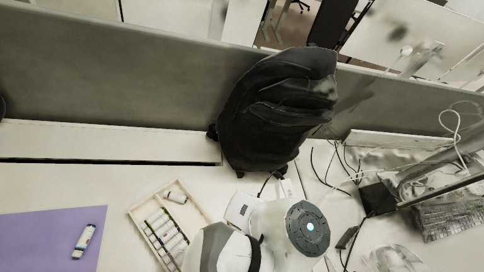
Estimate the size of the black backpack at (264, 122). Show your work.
True span: about 52.4 cm
Edges: (229, 164), (328, 49)
Apparent span = sqrt((328 - 229)^2 + (164 - 49)^2) = 152 px
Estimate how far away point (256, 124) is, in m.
0.680
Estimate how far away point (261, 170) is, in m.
0.835
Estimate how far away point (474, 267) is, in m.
0.865
